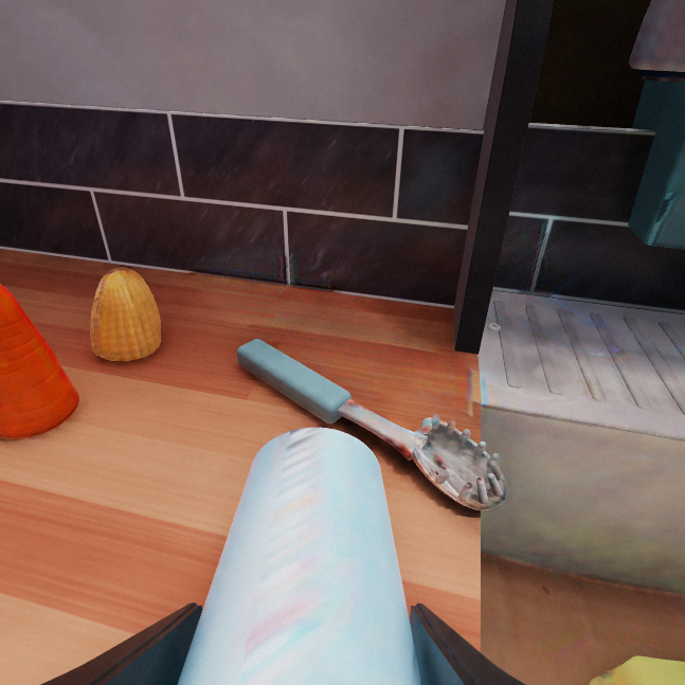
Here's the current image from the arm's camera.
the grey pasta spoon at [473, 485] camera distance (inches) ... 6.1
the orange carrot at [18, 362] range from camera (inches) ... 6.1
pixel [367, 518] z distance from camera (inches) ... 4.0
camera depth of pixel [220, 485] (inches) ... 6.1
